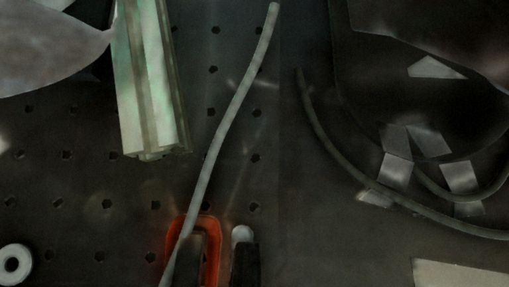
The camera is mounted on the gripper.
<question>In a straight line, how far is the spot at (99, 186) from the fingertips?
A: 7.2 inches
B: 3.4 inches
C: 15.4 inches
D: 1.6 inches</question>
<answer>B</answer>
<question>In a straight line, how far is the spot at (74, 233) from the fingertips?
A: 14.8 inches
B: 3.5 inches
C: 7.2 inches
D: 30.3 inches</question>
<answer>B</answer>
<question>In a straight line, how far is the spot at (260, 131) from the fingertips?
A: 2.5 inches
B: 4.4 inches</question>
<answer>A</answer>
